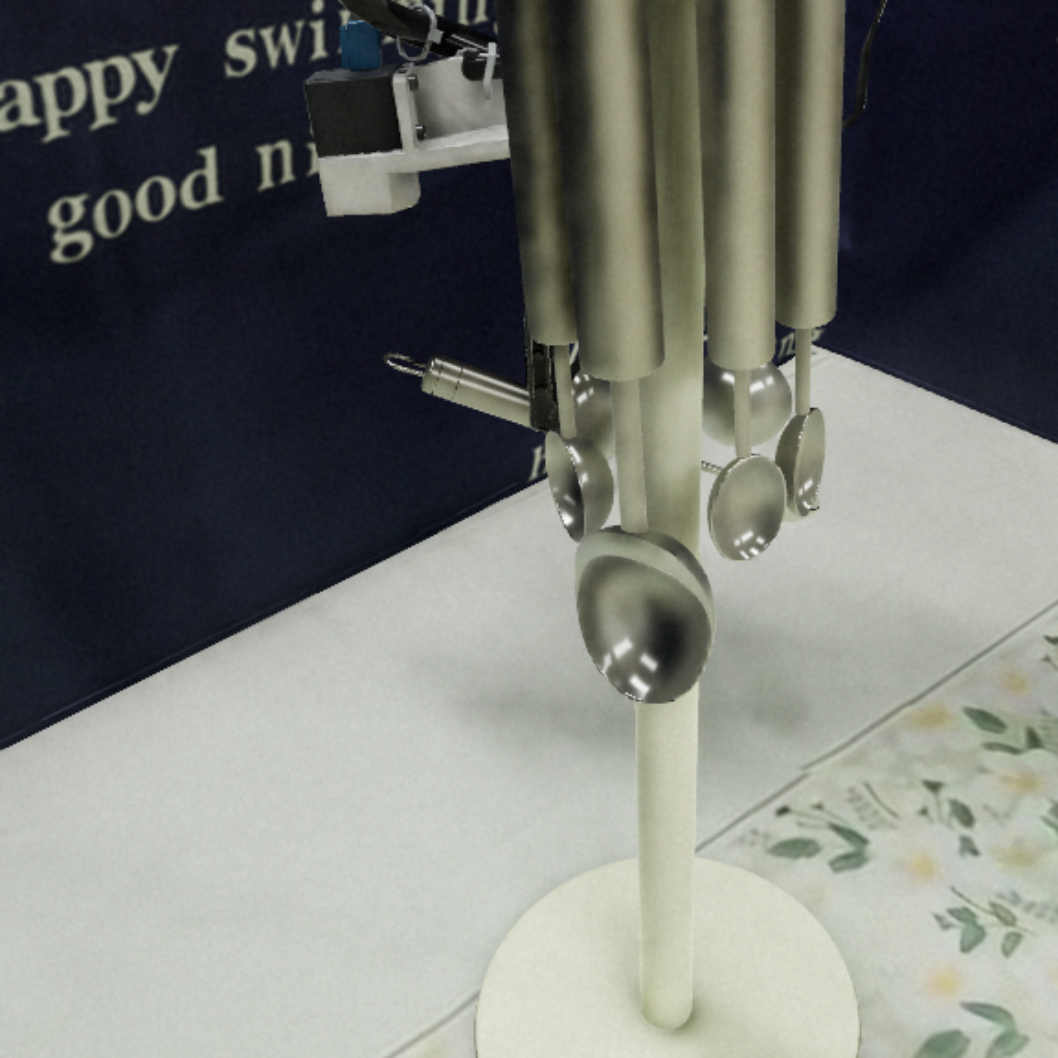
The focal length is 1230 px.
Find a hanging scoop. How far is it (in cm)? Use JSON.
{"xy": [731, 87], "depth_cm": 23.8}
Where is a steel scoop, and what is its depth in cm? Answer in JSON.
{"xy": [675, 610], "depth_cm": 34.0}
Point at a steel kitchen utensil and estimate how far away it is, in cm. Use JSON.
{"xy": [476, 388], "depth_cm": 46.3}
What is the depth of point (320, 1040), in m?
0.468
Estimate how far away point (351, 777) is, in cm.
57.8
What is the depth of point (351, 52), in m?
0.410
